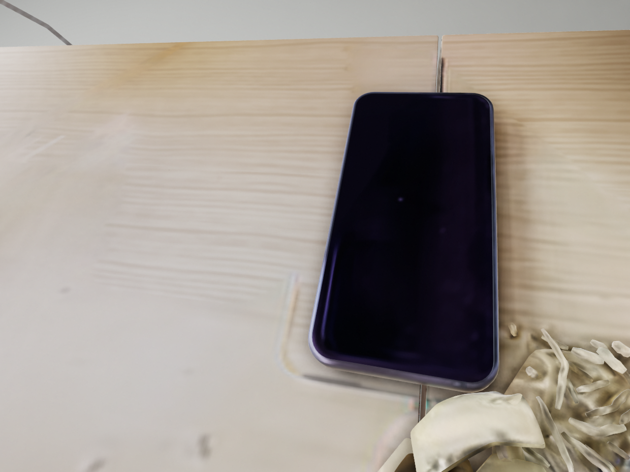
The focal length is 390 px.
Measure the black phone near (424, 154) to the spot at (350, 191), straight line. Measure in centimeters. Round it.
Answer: Approximately 4 centimetres.
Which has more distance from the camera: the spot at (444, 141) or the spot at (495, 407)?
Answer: The spot at (444, 141).
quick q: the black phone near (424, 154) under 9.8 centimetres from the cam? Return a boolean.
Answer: False
